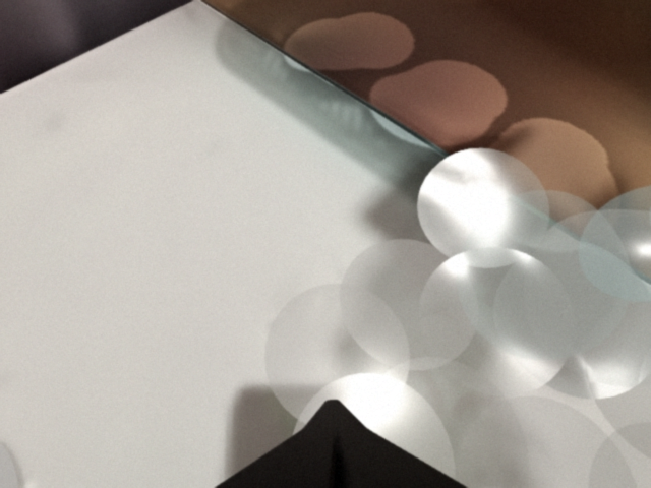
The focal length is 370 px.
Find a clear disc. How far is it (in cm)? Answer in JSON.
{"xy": [547, 458], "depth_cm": 13.0}
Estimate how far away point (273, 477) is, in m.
0.055
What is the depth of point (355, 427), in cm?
8.2
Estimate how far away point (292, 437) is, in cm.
7.5
